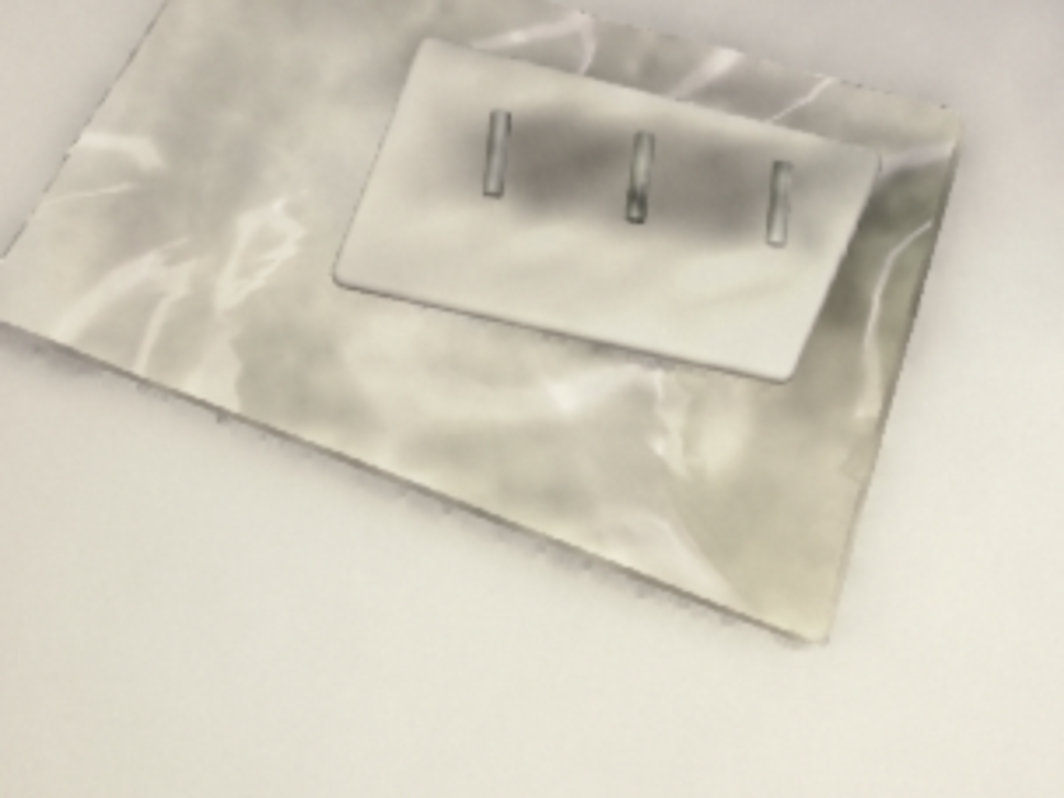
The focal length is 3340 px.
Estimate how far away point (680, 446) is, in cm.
47.4
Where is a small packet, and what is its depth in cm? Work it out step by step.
Position in the image: (460, 197)
Opposite edges: (67, 155), (897, 381)
Apparent size = √((897 - 67)² + (381 - 155)²) = 860 px
Physical size ≈ 12.5 cm
Distance from the camera = focal length · physical size / apparent size = 3340 · 12.5 / 860 = 48.5 cm
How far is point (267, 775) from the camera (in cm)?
46.4
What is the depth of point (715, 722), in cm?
46.6
